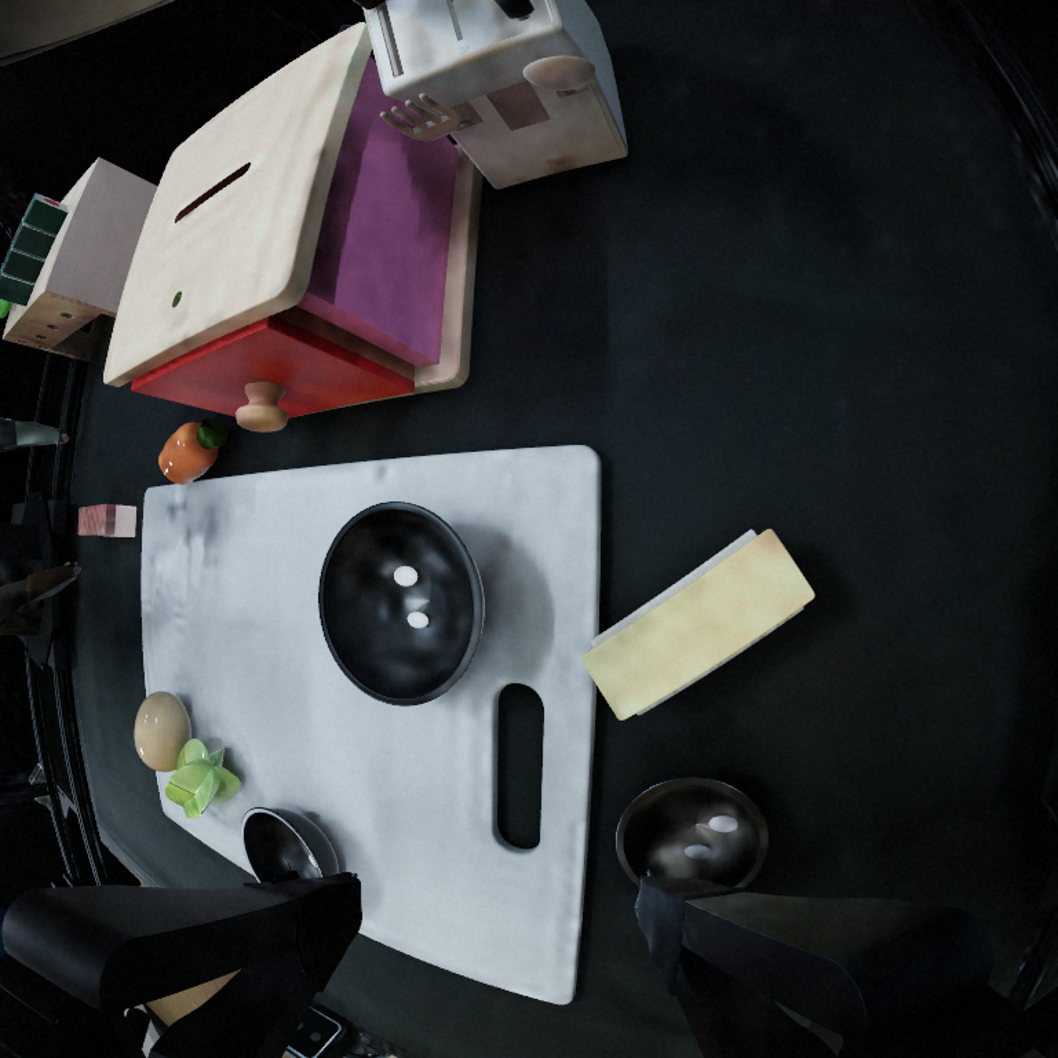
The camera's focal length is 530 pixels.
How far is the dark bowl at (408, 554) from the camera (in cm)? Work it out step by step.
Physical span ≈ 8.1 cm
Edges: (401, 501), (401, 706)
Span in the image = 706 - 501 = 205 px
Depth = focal length · physical span / span in the image = 530 · 8.1 / 205 = 20.9 cm
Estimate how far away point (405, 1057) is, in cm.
23.4
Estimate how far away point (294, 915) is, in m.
0.070
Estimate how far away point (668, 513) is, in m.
0.197
